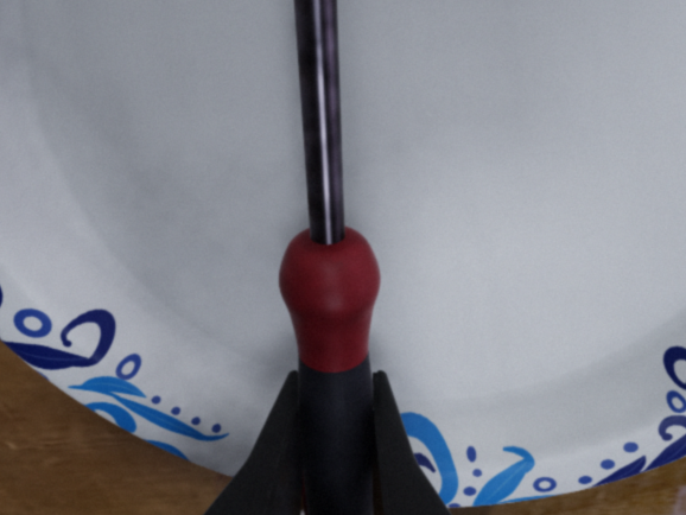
In this image, the depth of the surface at (313, 133) is roughly 98 mm.
The distance from the camera to the surface at (319, 269) is 106 mm.
In camera coordinates, the surface at (554, 105) has a depth of 140 mm.
From the viewpoint of this photo, the surface at (18, 230) is 158 mm away.
Between the surface at (622, 269) and the surface at (326, 280), the more distant from the lens is the surface at (622, 269).
The distance separating the surface at (326, 280) and the surface at (313, 133) is roughly 25 mm.
